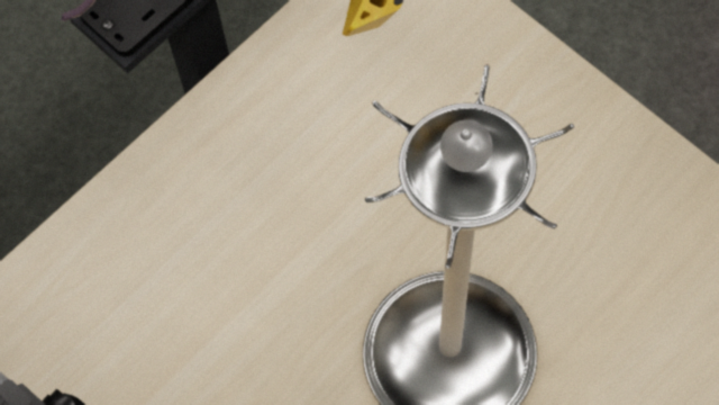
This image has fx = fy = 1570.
Compute the depth of the point at (303, 44) in camera coordinates. Answer in a sentence. -> The estimated depth of the point at (303, 44) from the camera is 4.8ft.
What's the depth to the silver metal stand located at (420, 339)? Answer in a sentence. -> In this image, the depth of the silver metal stand located at (420, 339) is roughly 4.4ft.
What is the direct line distance between the silver metal stand located at (420, 339) and the point at (63, 327)? Answer in a sentence. -> The segment joining the silver metal stand located at (420, 339) and the point at (63, 327) has a length of 1.0ft.
how far apart the point at (303, 44) and the point at (125, 190)
Answer in a sentence. -> The point at (303, 44) and the point at (125, 190) sit about 0.7ft from each other.
Estimate the true distance between the point at (417, 293) and the point at (148, 230). Answer in a sentence. -> Measured point to point, the point at (417, 293) and the point at (148, 230) are 0.8ft apart.
How far would I have to move to get from the point at (437, 352) to the point at (257, 327) in a straight line? Answer in a sentence. -> The estimated distance from the point at (257, 327) to the point at (437, 352) is 0.5ft.
How far away does the point at (257, 327) sit from the point where this was shot? Answer in a sentence. -> The range from the camera to the point at (257, 327) is 4.5ft.
